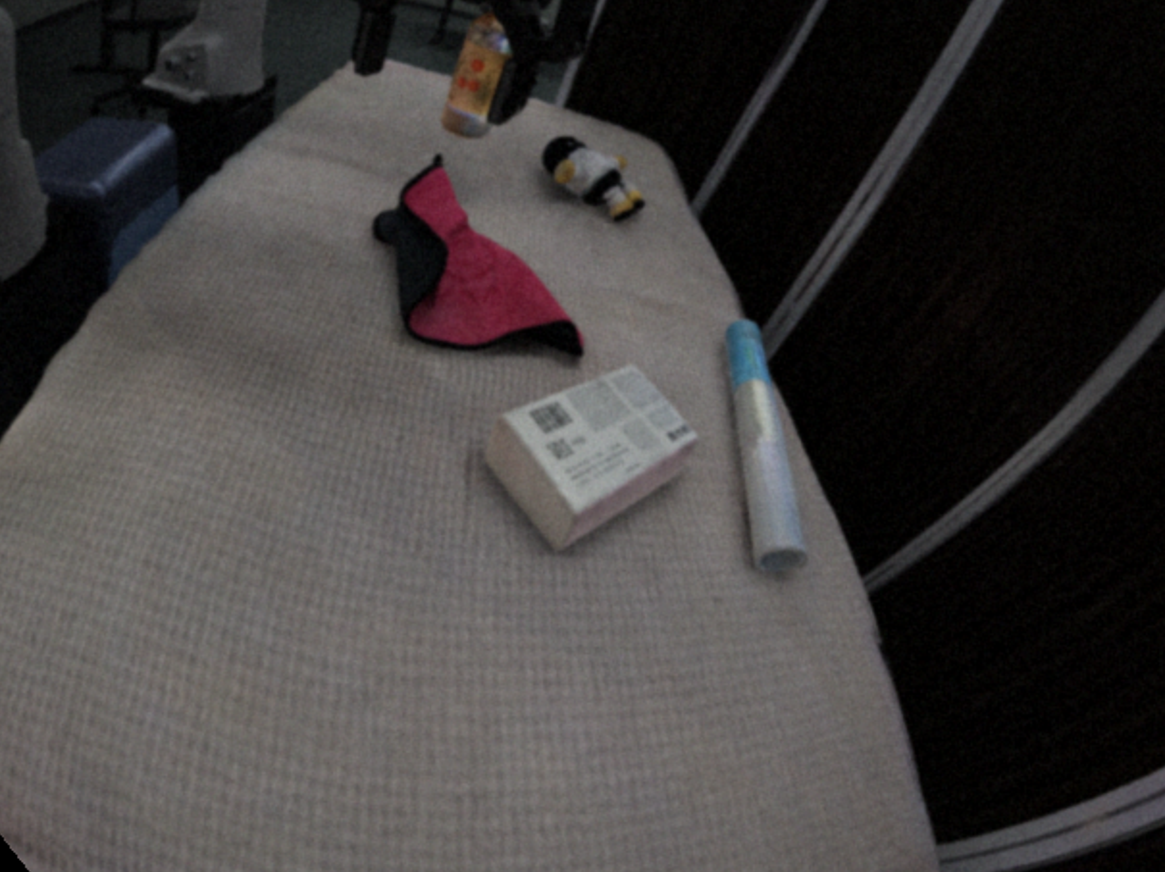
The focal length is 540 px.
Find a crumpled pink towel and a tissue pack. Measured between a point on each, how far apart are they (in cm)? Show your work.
Crumpled pink towel: at (455, 305), depth: about 48.8 cm
Tissue pack: at (557, 447), depth: about 36.2 cm
Difference in the image plane: about 16.1 cm
Depth difference = 48.8 - 36.2 = 12.6 cm
Straight-line distance = sqrt(difference in the image plane^2 + depth difference^2) = sqrt(16.1^2 + 12.6^2) = 20.4 cm
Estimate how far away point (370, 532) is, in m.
0.316
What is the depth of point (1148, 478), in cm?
36.9
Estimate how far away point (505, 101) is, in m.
0.255
